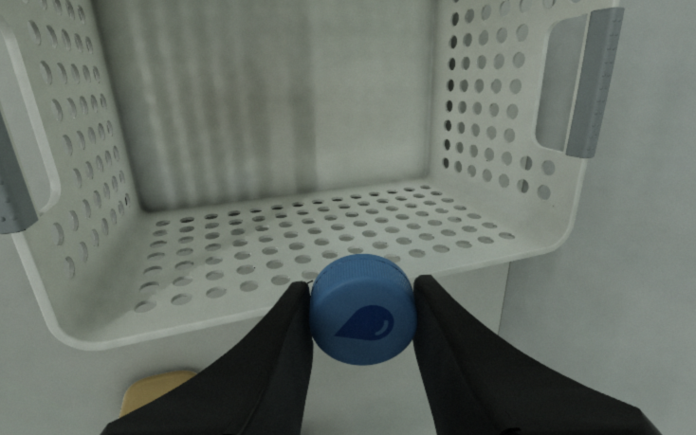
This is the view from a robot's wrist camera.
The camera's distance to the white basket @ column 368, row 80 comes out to twenty-nine centimetres.
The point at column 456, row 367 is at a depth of seven centimetres.
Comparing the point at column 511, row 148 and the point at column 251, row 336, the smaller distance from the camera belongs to the point at column 251, row 336.
